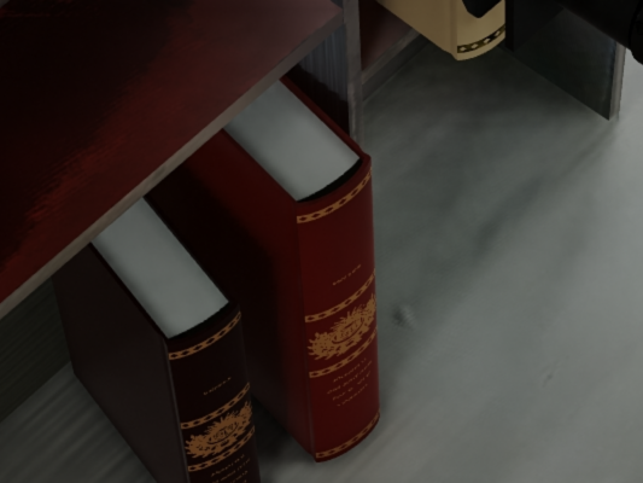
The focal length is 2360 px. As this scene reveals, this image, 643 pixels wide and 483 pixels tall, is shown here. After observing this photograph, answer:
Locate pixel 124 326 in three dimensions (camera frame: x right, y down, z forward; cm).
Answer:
(-11.1, 4.8, 133.5)

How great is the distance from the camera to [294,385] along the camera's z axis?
143.3 cm

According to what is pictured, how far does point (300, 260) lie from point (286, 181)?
0.166ft

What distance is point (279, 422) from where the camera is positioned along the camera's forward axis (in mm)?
1501

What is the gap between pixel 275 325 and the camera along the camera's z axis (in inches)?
55.03

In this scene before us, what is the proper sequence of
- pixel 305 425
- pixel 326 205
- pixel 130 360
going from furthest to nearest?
1. pixel 305 425
2. pixel 130 360
3. pixel 326 205

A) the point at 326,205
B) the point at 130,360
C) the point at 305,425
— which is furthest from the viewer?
the point at 305,425

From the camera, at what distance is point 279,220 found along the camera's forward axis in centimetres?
129.0

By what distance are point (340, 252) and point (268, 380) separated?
18.6 cm

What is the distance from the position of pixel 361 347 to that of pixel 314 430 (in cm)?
7.7

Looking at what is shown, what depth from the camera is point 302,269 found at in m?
1.31

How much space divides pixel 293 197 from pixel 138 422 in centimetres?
23.7

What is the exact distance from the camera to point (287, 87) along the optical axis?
1309 millimetres

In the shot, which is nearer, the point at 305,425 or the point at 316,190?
the point at 316,190

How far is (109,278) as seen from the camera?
1307 millimetres

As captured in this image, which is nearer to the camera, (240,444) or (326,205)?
(326,205)

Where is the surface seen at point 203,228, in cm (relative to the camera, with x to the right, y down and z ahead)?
(-7.1, -0.8, 140.7)

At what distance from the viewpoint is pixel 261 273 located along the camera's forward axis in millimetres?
1366

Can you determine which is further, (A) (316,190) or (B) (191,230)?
(B) (191,230)

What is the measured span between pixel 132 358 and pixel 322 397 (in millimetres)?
129

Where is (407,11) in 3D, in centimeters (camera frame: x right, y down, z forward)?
(4.7, -12.6, 129.4)

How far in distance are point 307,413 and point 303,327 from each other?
104 mm

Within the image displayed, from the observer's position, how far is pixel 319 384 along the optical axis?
4.620 ft
